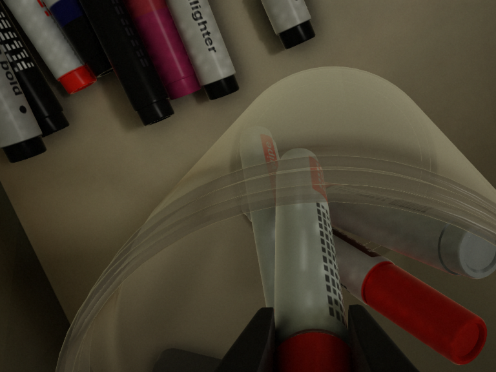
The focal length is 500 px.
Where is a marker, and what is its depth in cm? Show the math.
Position in the image: (194, 24)
Edges: (186, 51), (222, 36)
Span in the image = √((222 - 186)² + (51 - 36)²) = 39 px
True span ≈ 1.7 cm
Depth = focal length · true span / span in the image = 500 · 1.7 / 39 = 21.8 cm
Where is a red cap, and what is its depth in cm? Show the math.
Position in the image: (399, 295)
Edges: (371, 276), (481, 350)
Span in the image = √((481 - 371)² + (350 - 276)²) = 133 px
True span ≈ 4.1 cm
Depth = focal length · true span / span in the image = 500 · 4.1 / 133 = 15.4 cm
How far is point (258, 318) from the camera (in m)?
0.102
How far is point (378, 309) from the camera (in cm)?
16.5
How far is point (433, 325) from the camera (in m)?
0.144
